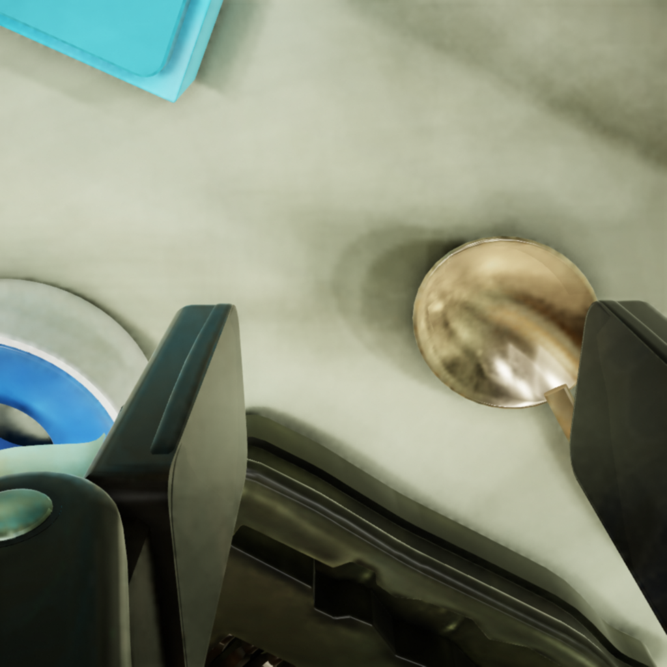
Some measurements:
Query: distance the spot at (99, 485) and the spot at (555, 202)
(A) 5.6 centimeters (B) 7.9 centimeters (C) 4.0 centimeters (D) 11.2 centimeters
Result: (D)
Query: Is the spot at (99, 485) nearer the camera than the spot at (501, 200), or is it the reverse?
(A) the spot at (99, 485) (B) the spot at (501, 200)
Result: (A)
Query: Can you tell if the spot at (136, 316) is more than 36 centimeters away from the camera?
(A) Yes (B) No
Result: (B)
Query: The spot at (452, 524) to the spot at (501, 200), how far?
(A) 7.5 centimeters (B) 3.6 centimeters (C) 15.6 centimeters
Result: (A)
